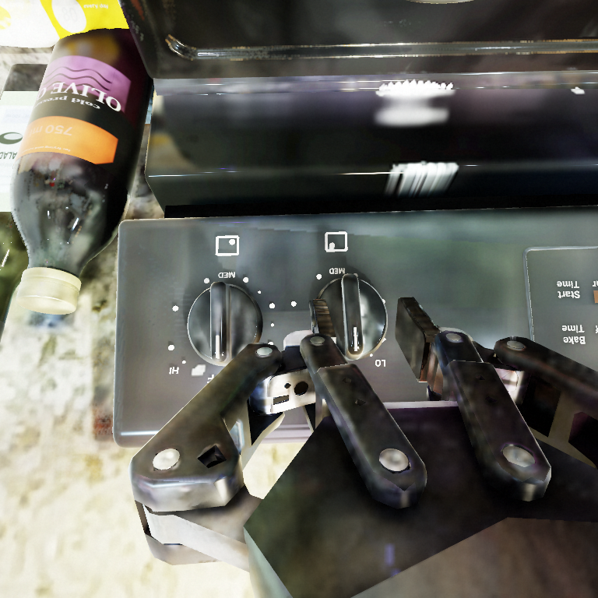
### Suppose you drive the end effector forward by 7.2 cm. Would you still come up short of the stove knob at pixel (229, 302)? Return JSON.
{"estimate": false}

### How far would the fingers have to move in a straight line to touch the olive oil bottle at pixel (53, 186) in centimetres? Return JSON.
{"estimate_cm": 21.5}

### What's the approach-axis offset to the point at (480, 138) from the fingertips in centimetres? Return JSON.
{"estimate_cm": 16.7}

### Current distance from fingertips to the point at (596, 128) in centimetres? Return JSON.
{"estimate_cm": 29.2}

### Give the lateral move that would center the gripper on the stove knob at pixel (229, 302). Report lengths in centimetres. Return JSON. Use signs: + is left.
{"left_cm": 6.9}

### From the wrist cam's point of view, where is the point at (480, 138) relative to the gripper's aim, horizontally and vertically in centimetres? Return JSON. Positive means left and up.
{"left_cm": -12.2, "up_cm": 7.8}

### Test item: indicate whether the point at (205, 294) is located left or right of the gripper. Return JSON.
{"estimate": "left"}

